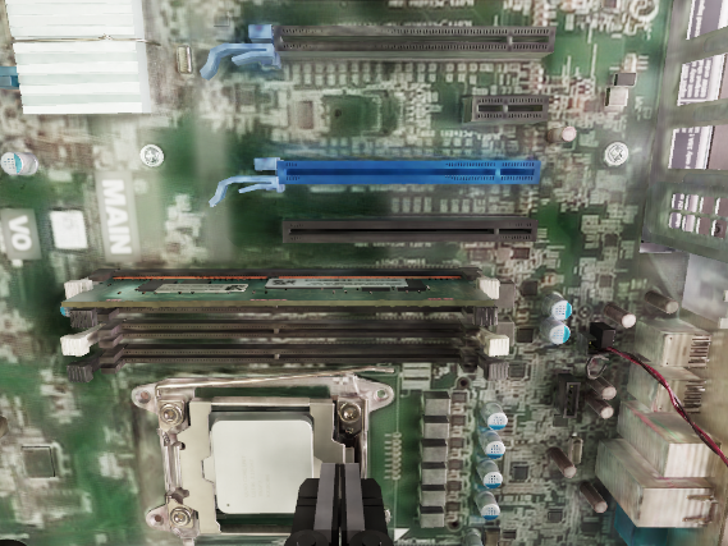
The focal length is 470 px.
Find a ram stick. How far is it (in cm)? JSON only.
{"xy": [216, 287], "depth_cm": 15.6}
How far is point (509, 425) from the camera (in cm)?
19.1
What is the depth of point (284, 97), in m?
0.16
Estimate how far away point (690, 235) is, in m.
0.15
